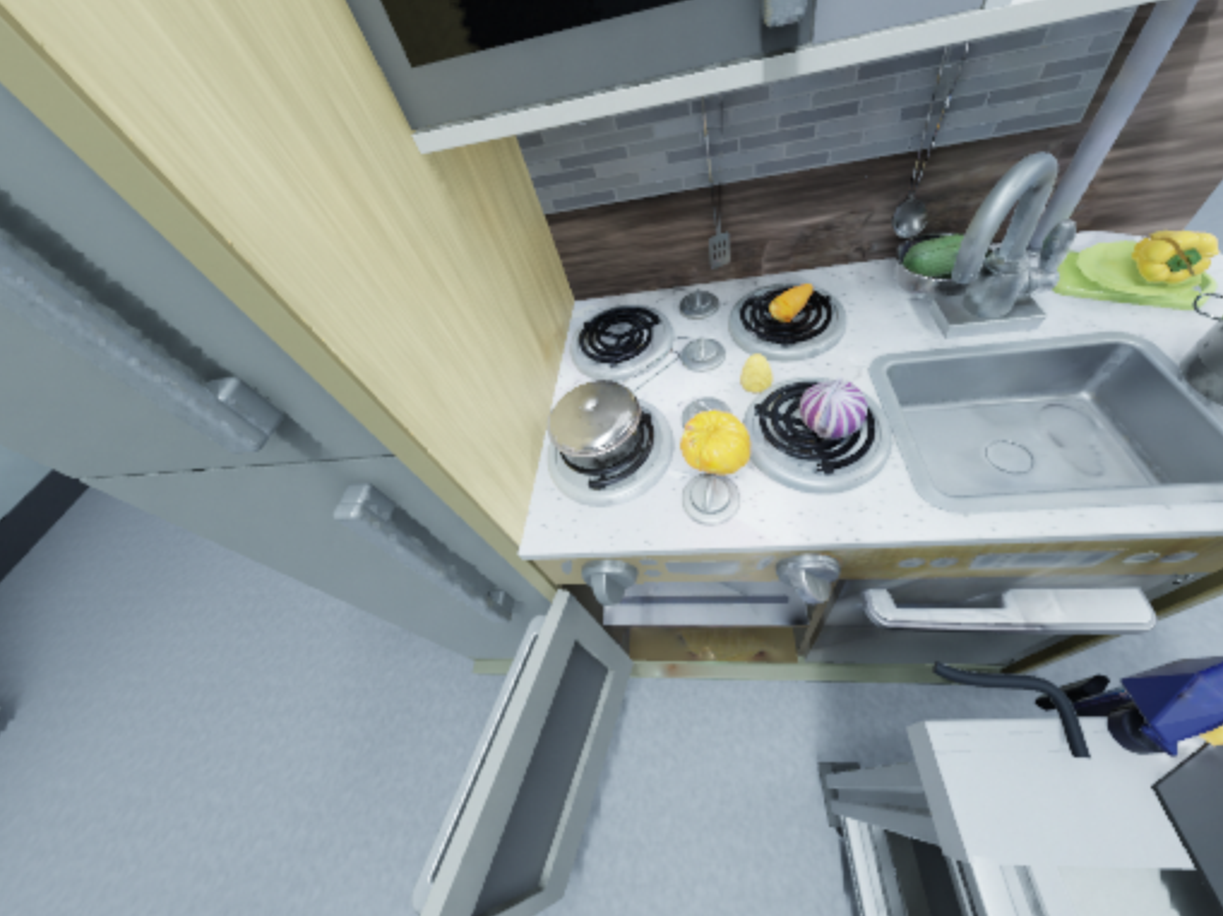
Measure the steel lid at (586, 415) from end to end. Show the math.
Physical size ≈ 8.5 cm
Endpoints: (550, 415), (636, 415)
Size in pixels = 636 - 550 = 86 px
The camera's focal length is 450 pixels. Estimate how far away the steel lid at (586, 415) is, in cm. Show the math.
Depth = focal length × physical size / size in pixels = 450 × 8.5 / 86 = 44.5 cm
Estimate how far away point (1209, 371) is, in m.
0.369
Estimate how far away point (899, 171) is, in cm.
49.6
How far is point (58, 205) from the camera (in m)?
0.174
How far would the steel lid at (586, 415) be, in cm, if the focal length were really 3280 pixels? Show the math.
Depth = focal length × physical size / size in pixels = 3280 × 8.5 / 86 = 324.2 cm
